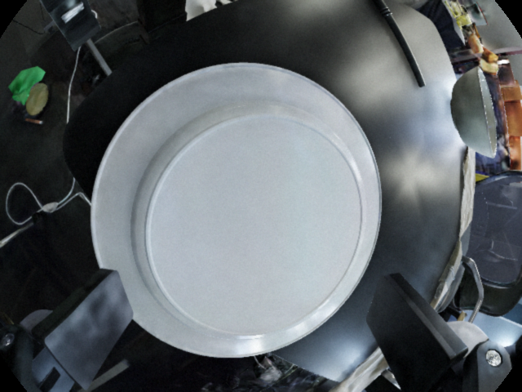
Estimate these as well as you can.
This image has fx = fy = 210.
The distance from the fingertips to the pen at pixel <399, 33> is 252 millimeters.
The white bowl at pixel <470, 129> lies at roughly 162 millimeters from the camera.
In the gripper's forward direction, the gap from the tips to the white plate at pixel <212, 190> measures 27 millimeters.
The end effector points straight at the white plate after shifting 16 millimeters left and 28 millimeters up.
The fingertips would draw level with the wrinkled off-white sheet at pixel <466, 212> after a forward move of 176 millimeters.
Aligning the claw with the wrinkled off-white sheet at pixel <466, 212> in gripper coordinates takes 381 millimeters right and 39 millimeters down.
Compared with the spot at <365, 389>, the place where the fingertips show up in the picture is higher.
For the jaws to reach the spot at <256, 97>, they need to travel 3 millimeters right, 73 millimeters up and 44 millimeters forward.
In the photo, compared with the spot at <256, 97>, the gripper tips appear lower.
